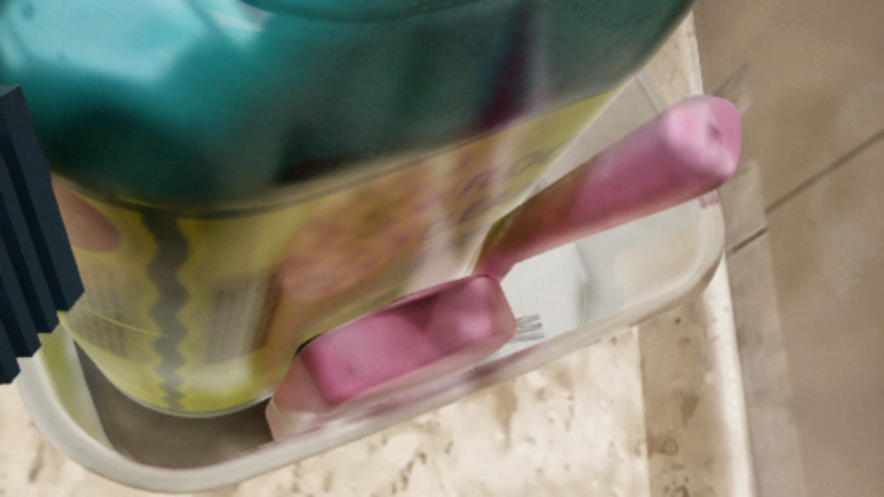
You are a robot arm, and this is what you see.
- Would moving the gripper 20 centimetres in its pointing direction leave it still before the pink brush handle? Yes or no?
= no
- Work out where to send the fingers, relative to themselves, to reach the point at <833, 204>. (Unit: cm) Digits only. Positive means right and down and forward.
= 15.0, 9.9, 19.8
- gap between jaw tips and the point at <857, 88>? (Unit: cm) Digits only.
= 27.9
- Is the target, the pink brush handle, left or right of where the fingers are?
= right
- Horizontal and vertical move so the jaws point at the point at <366, 389>? (Unit: cm) Digits only. Use signs: + is right and down.
= -2.7, 11.0
- How far in front of the tool tip does the point at <366, 389> sit along the tool axis, ignoring sideways offset? (Unit: cm) Digits only.
= 9.5
